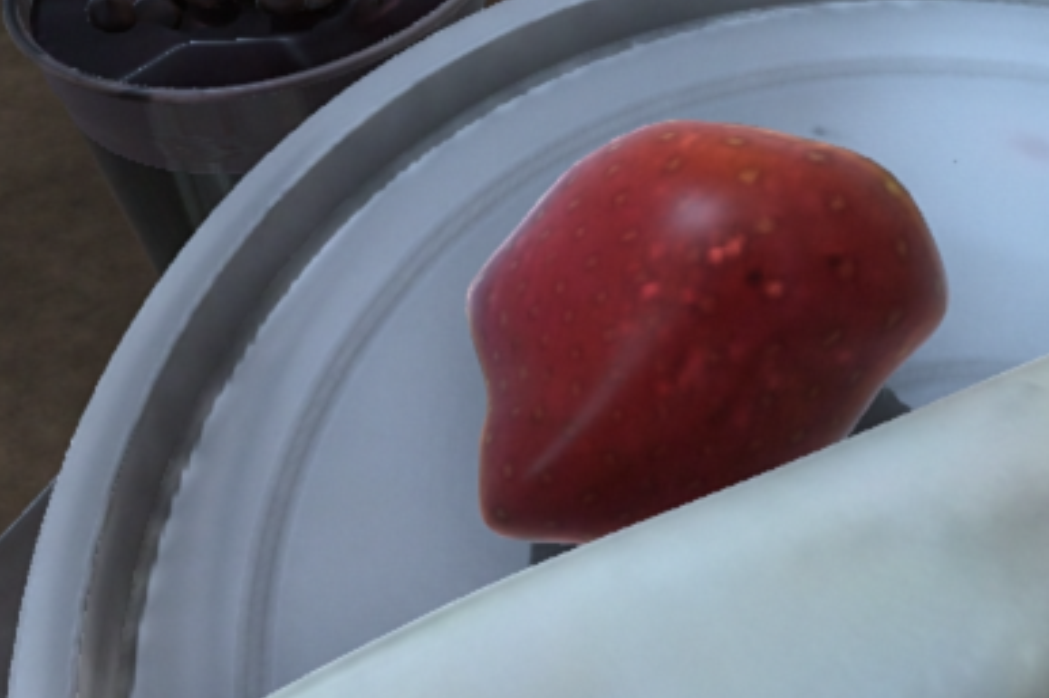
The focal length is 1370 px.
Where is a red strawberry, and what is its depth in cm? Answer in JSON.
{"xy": [601, 316], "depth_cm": 11.3}
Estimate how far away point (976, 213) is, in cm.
15.5
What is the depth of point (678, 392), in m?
0.111
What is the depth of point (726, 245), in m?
0.110
